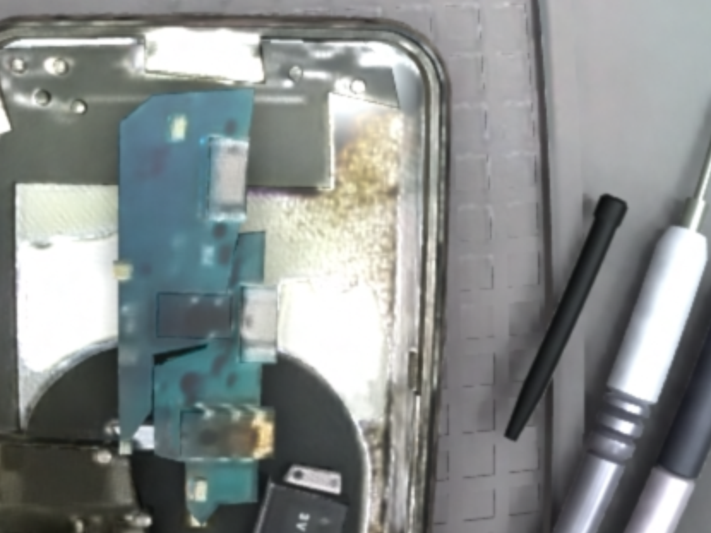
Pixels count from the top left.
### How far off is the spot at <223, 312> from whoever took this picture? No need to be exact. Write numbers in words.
twelve centimetres

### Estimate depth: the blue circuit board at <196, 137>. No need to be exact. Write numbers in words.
twelve centimetres

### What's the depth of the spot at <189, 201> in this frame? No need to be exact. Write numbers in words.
twelve centimetres

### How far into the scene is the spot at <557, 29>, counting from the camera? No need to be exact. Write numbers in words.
thirteen centimetres

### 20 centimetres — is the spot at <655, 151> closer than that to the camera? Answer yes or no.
yes

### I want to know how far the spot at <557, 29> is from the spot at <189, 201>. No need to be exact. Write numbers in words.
six centimetres

